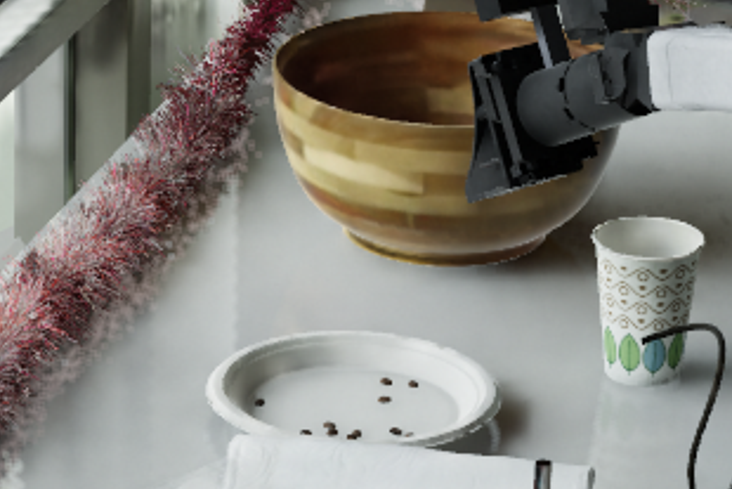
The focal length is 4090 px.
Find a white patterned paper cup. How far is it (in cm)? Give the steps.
Location: (636, 272)
Edge pixels: (649, 217), (649, 386)
Size in pixels = 386 - 217 = 169 px
Physical size: about 13.6 cm
Depth = focal length * physical size / size in pixels = 4090 * 13.6 / 169 = 329.1 cm
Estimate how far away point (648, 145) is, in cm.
371.6
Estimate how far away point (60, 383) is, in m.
3.146
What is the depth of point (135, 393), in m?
3.138
